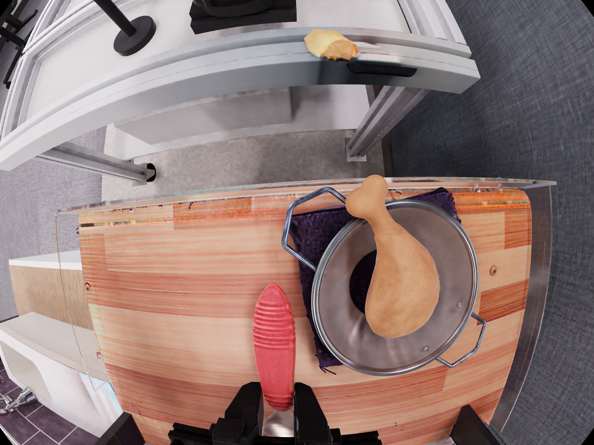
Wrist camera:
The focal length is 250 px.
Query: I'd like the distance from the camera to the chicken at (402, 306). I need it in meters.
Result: 0.103 m
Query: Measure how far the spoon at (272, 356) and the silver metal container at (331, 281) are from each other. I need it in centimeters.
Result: 5.1 cm
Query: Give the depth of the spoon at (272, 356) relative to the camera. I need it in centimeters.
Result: 11.3 cm
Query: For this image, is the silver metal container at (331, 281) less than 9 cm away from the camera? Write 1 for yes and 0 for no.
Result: 0
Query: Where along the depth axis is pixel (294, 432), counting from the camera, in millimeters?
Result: 94 mm
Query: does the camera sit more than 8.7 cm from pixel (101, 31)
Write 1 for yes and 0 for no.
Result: 1
